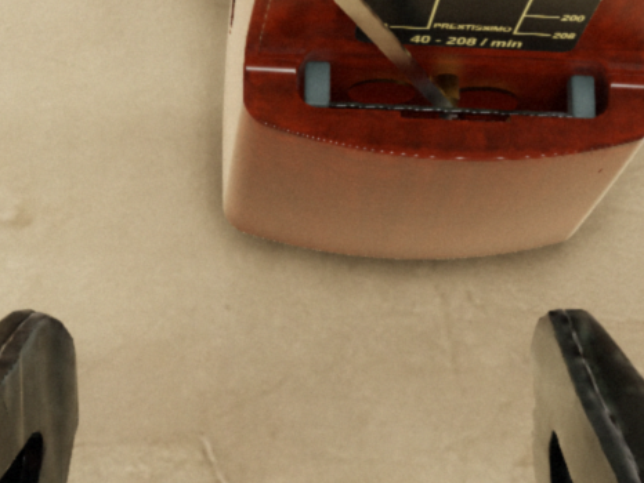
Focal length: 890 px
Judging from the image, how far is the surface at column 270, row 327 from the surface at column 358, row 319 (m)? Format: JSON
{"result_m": 0.022}
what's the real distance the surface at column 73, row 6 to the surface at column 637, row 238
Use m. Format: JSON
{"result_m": 0.160}
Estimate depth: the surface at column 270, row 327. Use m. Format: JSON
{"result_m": 0.224}
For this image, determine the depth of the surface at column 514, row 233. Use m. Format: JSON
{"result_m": 0.213}
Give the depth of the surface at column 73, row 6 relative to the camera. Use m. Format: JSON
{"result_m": 0.235}
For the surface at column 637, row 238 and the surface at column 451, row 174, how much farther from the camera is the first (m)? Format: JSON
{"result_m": 0.061}
